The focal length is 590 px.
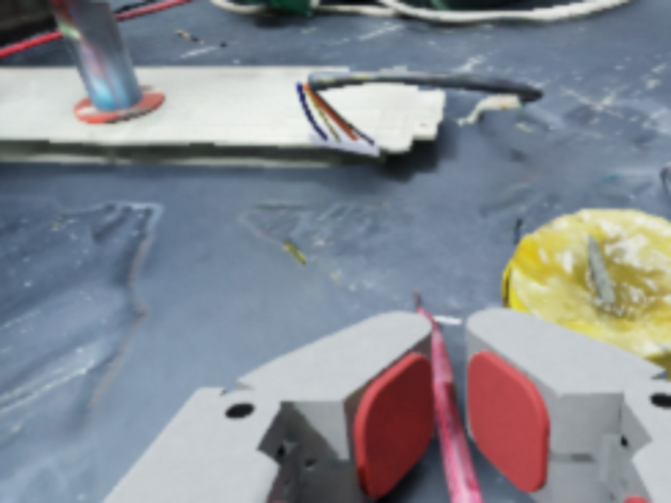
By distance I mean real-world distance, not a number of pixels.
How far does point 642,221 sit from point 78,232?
9.26 inches

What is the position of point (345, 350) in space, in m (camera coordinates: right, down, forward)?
(0.004, 0.025, 0.146)

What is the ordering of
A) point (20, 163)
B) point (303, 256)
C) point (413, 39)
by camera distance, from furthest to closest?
1. point (413, 39)
2. point (20, 163)
3. point (303, 256)

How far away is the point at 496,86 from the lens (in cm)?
23.3

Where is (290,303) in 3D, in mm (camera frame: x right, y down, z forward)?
(-15, 20, 224)

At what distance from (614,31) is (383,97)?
0.221m

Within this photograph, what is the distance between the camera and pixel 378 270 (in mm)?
232

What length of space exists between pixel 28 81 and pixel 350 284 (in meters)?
0.257

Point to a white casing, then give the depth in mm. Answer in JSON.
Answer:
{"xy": [353, 119], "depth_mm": 296}

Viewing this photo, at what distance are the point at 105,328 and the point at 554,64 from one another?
310mm

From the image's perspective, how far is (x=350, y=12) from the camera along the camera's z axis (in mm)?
488

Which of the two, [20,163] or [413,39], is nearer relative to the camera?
[20,163]

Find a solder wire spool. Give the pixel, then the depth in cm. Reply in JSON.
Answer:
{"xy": [105, 48], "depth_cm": 31.0}

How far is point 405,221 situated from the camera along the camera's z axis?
25.6cm

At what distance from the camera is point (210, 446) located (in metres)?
0.113

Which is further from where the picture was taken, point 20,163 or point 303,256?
point 20,163

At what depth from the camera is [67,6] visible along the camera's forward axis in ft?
0.973

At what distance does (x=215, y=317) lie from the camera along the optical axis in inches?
8.80

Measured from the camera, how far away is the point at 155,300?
236mm
